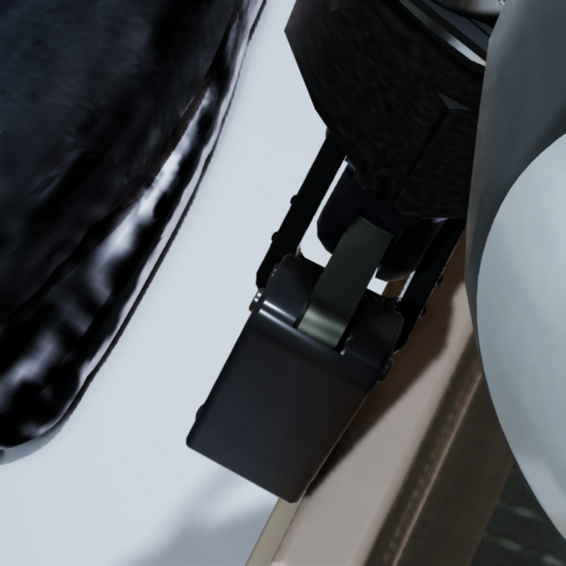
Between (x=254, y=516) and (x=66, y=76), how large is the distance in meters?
0.157

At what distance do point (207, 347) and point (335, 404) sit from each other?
0.947 feet

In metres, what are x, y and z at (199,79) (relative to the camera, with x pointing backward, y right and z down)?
(-0.661, -0.029, -0.071)

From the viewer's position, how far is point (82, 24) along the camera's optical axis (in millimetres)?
637

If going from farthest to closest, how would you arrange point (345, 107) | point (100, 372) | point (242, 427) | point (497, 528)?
point (497, 528) → point (100, 372) → point (242, 427) → point (345, 107)

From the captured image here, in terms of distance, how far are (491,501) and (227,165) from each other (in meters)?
0.166

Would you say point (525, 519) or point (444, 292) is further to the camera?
point (525, 519)

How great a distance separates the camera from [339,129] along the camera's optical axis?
0.363 meters

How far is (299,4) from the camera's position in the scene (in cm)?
36.6

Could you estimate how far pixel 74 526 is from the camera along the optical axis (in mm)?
614

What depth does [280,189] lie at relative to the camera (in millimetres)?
691

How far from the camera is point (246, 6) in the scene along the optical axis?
27.89 inches

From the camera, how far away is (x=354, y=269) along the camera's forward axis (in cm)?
37.1

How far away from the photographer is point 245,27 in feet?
2.331

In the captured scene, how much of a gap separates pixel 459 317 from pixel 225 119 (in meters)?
0.286

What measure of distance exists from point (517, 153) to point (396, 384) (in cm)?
25.1

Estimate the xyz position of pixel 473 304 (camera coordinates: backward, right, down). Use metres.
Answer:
(-0.195, 0.020, 0.002)

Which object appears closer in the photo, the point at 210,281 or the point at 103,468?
the point at 103,468

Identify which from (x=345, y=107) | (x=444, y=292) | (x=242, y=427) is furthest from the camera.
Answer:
(x=444, y=292)

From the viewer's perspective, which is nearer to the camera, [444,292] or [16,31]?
[444,292]

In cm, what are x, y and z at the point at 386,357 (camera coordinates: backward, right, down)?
(-36.0, 2.0, 1.4)

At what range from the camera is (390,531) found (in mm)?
422
